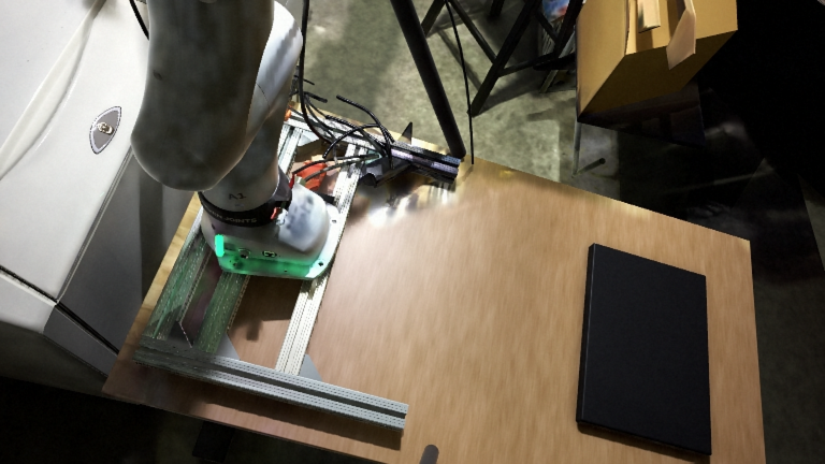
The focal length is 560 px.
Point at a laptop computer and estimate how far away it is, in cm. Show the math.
Position in the image: (649, 360)
Edges: (643, 440), (656, 261)
Span in pixels = √((656 - 643)² + (440 - 261)²) = 179 px
Physical span ≈ 33.9 cm
Distance = focal length · physical span / span in pixels = 560 · 33.9 / 179 = 106.1 cm
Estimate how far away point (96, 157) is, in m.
0.91
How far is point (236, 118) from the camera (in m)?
0.56
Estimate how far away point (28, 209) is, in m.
0.83
